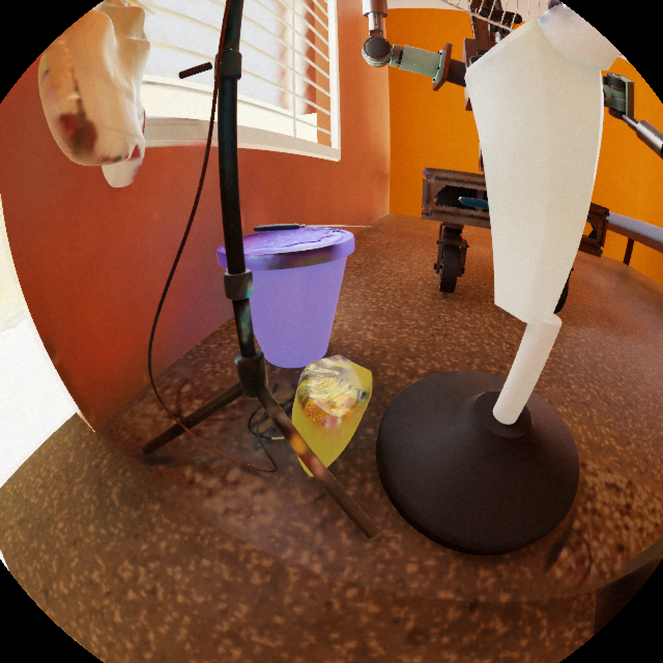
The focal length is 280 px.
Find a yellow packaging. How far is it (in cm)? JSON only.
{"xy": [332, 402], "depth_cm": 26.5}
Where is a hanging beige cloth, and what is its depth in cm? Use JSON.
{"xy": [112, 132], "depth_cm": 15.6}
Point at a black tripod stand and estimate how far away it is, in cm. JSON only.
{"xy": [253, 380], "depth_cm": 28.3}
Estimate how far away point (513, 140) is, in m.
0.165
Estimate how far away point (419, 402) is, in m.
0.363
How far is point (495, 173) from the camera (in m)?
0.200
